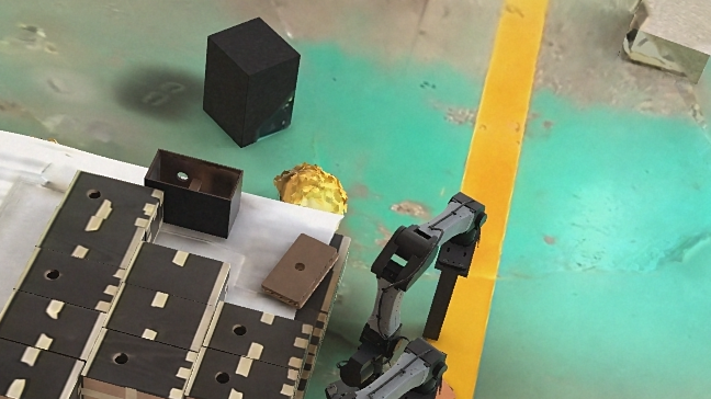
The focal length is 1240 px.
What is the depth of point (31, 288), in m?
2.72
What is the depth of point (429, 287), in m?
3.34
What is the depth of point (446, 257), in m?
2.91
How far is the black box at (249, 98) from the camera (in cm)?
353.6
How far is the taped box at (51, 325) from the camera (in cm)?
273.3
